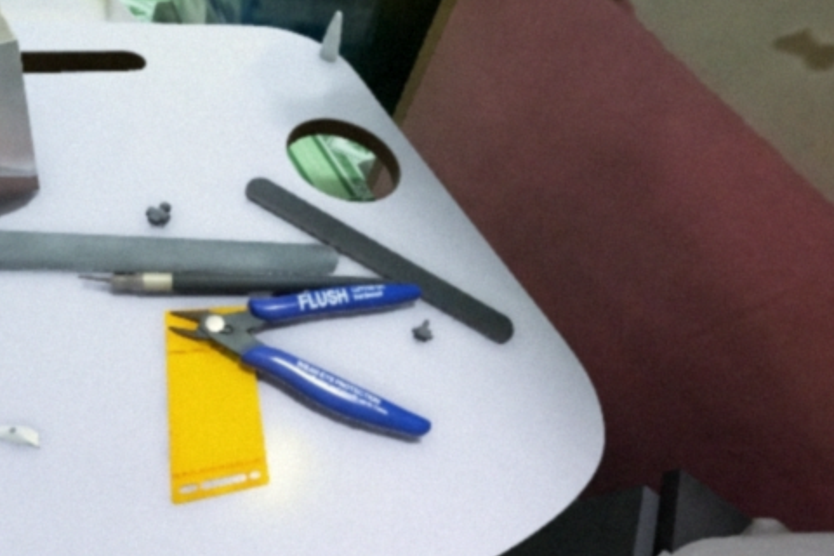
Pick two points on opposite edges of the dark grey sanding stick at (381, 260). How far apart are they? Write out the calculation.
Physical size ~ 17.8 cm
Edges: (248, 183), (512, 336)
Apparent size = sqrt((512 - 248)**2 + (336 - 183)**2) = 305 px
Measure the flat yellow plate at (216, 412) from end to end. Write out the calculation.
Physical size ~ 6.5 cm
Edges: (214, 342), (220, 495)
Apparent size = sqrt((220 - 214)**2 + (495 - 342)**2) = 153 px
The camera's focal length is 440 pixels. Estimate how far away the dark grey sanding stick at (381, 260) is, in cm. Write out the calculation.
Depth = focal length * physical size / apparent size = 440 * 17.8 / 305 = 25.7 cm
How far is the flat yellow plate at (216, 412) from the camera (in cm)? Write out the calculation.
Depth = focal length * physical size / apparent size = 440 * 6.5 / 153 = 18.7 cm
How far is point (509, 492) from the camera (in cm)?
21.4
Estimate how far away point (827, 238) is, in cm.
28.9
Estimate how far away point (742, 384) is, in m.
0.352
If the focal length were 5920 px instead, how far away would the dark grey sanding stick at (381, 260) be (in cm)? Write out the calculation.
Depth = focal length * physical size / apparent size = 5920 * 17.8 / 305 = 345.5 cm
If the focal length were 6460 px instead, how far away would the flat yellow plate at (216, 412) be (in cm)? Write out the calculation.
Depth = focal length * physical size / apparent size = 6460 * 6.5 / 153 = 274.4 cm
